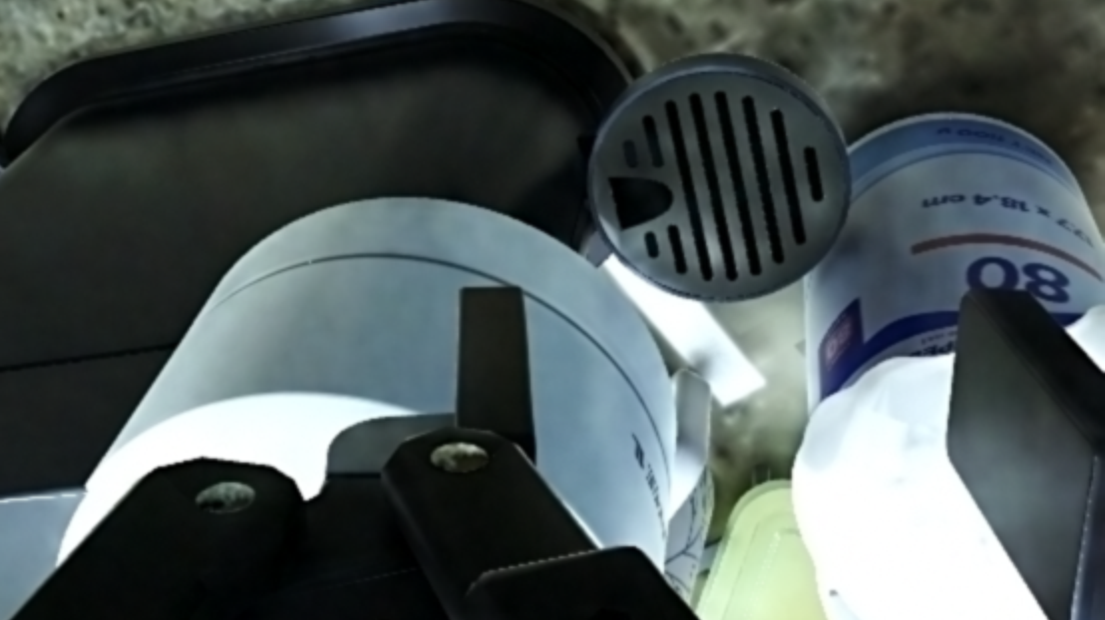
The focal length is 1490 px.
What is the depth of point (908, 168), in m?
0.524
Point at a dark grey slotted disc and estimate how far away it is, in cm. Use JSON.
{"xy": [723, 226], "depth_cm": 52.9}
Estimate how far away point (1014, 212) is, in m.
0.484
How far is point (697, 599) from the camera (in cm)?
68.0
